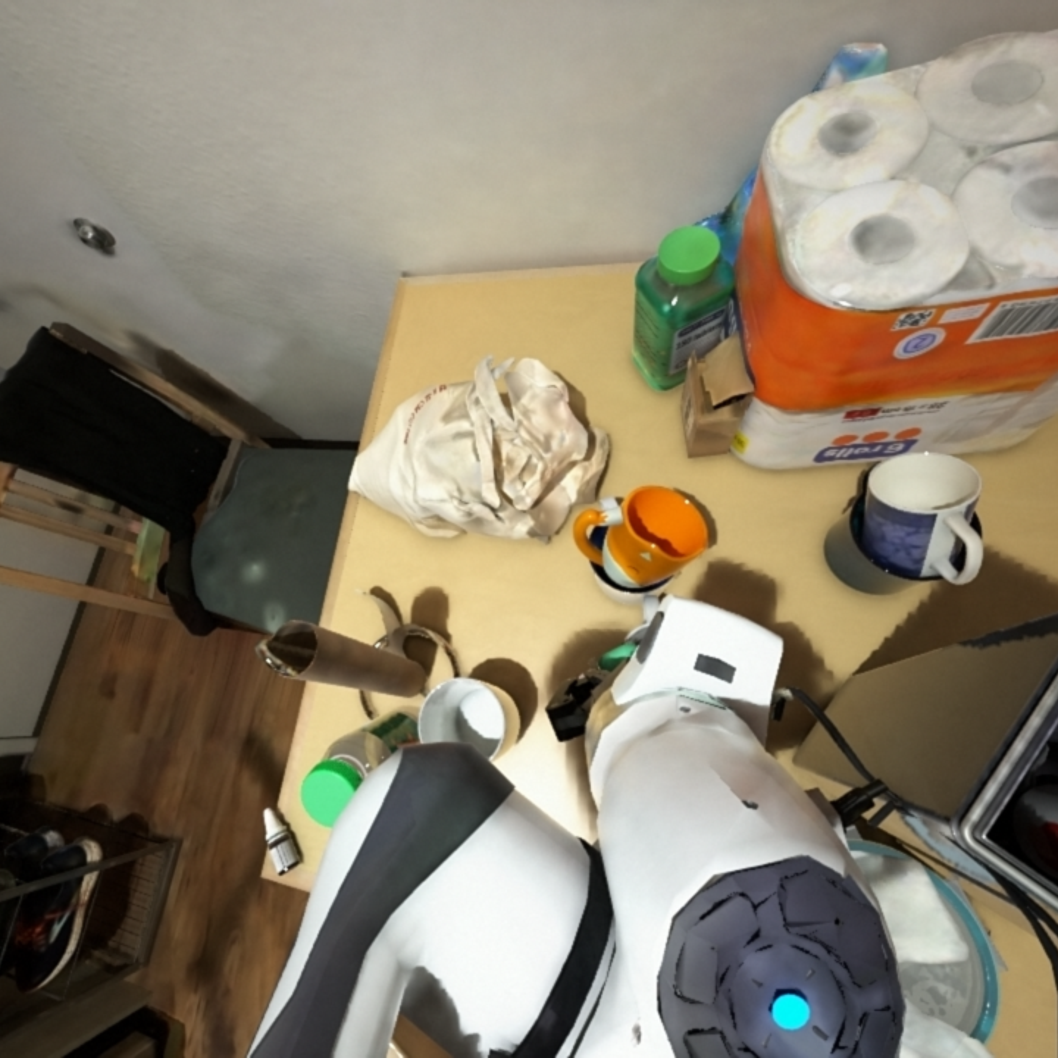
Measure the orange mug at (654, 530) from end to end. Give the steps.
Real size: about 11.6 cm
Opposite edges: (590, 559), (699, 512)
Apparent size = sqrt((699 - 590)^2 + (559 - 512)^2) = 119 px
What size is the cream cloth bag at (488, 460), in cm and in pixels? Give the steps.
Real size: about 25.5 cm
Opposite edges: (414, 528), (567, 390)
Apparent size = sqrt((567 - 414)^2 + (528 - 390)^2) = 206 px
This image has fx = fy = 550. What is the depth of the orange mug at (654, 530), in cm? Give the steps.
Depth = focal length * real size / apparent size = 550 * 11.6 / 119 = 53.6 cm
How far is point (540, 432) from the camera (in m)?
0.619
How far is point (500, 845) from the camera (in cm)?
21.8
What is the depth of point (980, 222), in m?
0.382
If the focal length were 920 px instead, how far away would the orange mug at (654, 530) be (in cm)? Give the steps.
Depth = focal length * real size / apparent size = 920 * 11.6 / 119 = 89.7 cm
